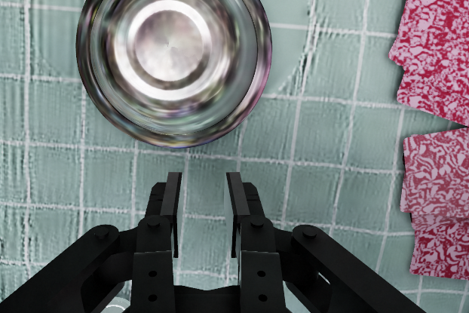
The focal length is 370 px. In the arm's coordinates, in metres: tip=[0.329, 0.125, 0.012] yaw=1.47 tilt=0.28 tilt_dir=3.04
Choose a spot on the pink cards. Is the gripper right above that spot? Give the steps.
Pink cards: pixel (447, 188)
Going straight down, the gripper lands at: (202, 155)
Gap right in the picture ~ 0.178 m
Gap up in the picture ~ -0.022 m
Picture right, in the arm's axes = (cos(yaw), sin(yaw)) = (cos(1.47), sin(1.47)) = (0.101, 0.995)
Picture up, in the arm's axes = (-sin(yaw), cos(yaw)) = (-0.995, 0.101)
Move = gap right * picture right + gap up * picture up = 0.178 * (0.101, 0.995) + (-0.022) * (-0.995, 0.101) = (0.040, 0.175) m
Target = tip + move = (0.329, 0.125) + (0.040, 0.175) = (0.369, 0.300) m
Length of the move = sqrt(0.040**2 + 0.175**2) = 0.180 m
Lined up (within 0.02 m)? 0.180 >= 0.02, so no
